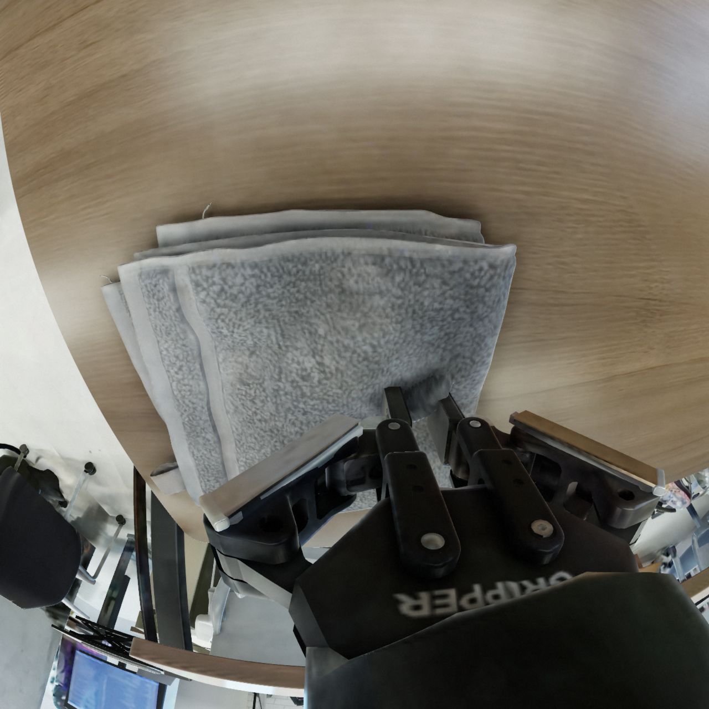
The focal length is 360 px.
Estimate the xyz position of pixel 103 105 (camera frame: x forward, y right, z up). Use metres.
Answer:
(0.105, -0.110, 0.109)

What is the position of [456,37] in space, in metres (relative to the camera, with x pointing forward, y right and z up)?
(0.097, 0.039, 0.122)

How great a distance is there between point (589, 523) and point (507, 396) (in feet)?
0.40

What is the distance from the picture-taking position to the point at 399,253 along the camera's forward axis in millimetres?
123

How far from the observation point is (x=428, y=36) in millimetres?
98

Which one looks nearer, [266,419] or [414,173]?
[414,173]

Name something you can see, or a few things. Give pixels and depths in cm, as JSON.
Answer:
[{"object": "side chair", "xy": [85, 575], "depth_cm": 118.6}]

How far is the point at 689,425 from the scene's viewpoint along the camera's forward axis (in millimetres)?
215

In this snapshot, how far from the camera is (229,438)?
18.2cm

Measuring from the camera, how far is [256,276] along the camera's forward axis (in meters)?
0.13

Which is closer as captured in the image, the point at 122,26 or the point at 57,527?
the point at 122,26

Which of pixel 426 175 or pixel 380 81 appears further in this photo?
pixel 426 175

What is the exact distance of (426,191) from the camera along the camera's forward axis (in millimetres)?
133

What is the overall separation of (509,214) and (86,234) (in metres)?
0.20

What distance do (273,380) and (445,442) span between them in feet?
0.26

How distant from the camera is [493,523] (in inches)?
3.01

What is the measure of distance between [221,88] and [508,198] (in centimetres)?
12.6

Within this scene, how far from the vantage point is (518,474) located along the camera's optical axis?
0.09 m
